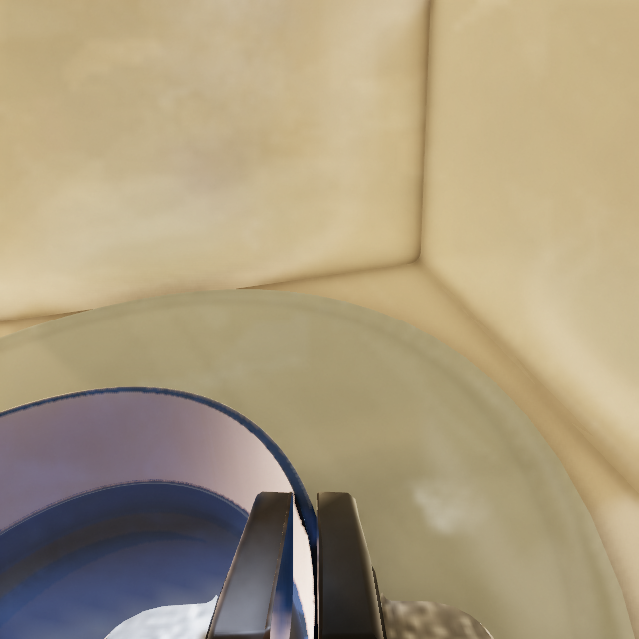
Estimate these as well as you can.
point (x=421, y=505) range from camera	13.5 centimetres
point (x=342, y=38) depth	24.3 centimetres
farther target (point (x=71, y=178), point (x=607, y=106))	point (x=71, y=178)
